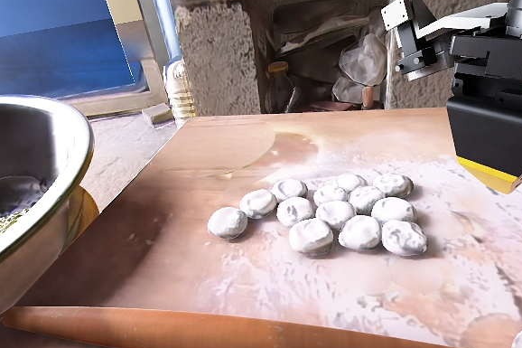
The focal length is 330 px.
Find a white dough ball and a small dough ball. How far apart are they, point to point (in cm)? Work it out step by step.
White dough ball: pixel (414, 240), depth ≈ 23.9 cm
Small dough ball: pixel (302, 240), depth ≈ 25.1 cm
Gap across the image ≈ 7.9 cm
Depth gap = 25.1 - 23.9 = 1.2 cm
Total distance = sqrt(gap across the image^2 + depth gap^2) = sqrt(7.9^2 + 1.2^2) = 8.0 cm
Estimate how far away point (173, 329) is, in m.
0.19
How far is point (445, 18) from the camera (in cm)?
20.6
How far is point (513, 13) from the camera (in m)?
0.18
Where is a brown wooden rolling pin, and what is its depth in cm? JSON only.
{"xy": [99, 327], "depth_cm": 20.0}
